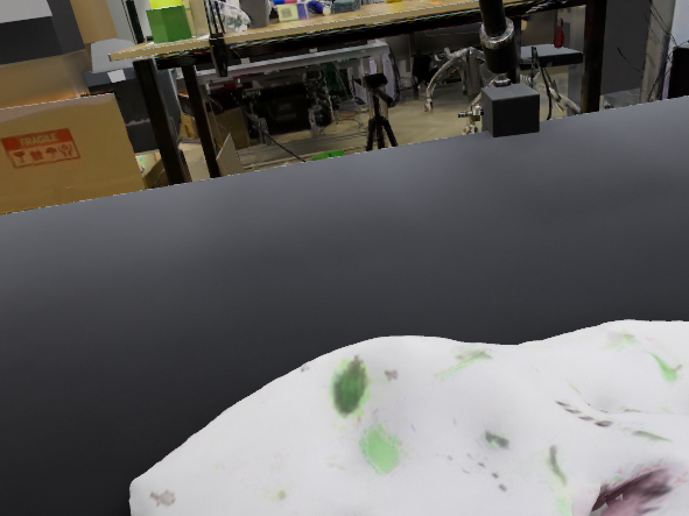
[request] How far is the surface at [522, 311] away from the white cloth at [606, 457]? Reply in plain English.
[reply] The vector from the surface at [522, 311] to the white cloth at [606, 457] has a length of 12 cm.
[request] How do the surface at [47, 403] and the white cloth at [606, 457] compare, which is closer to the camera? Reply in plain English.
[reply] In this photo, of the surface at [47, 403] and the white cloth at [606, 457], the one closer to the camera is the white cloth at [606, 457].
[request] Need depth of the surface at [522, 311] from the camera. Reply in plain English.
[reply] Relative to the camera, the surface at [522, 311] sits at a depth of 25 cm.
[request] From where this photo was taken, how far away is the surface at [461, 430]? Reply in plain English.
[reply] From the lens, the surface at [461, 430] is about 15 cm away.
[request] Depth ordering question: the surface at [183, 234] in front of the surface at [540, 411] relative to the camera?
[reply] no
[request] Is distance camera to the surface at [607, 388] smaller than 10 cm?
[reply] no
